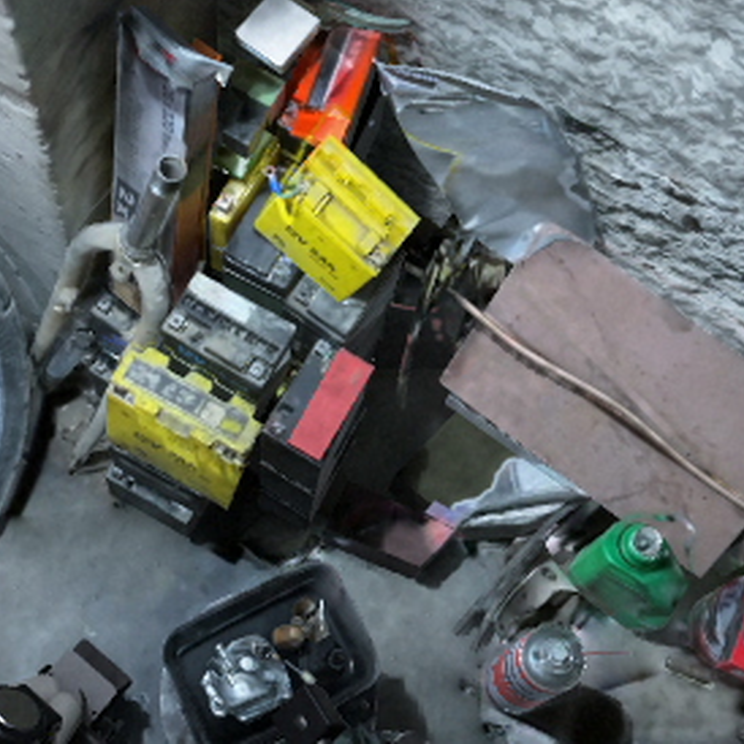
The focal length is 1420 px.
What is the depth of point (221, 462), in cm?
134.3
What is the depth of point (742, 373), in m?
1.416
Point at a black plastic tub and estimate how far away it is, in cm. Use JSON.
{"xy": [259, 612], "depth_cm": 128.3}
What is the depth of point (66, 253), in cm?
138.6
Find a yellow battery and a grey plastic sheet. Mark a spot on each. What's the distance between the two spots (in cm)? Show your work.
Yellow battery: pixel (338, 221), depth ≈ 124.8 cm
Grey plastic sheet: pixel (460, 139), depth ≈ 131.3 cm
Gap in the image plane ≈ 14.2 cm
Depth gap = 131.3 − 124.8 = 6.5 cm
Total distance = √(gap in the image plane² + depth gap²) = √(14.2² + 6.5²) = 15.6 cm
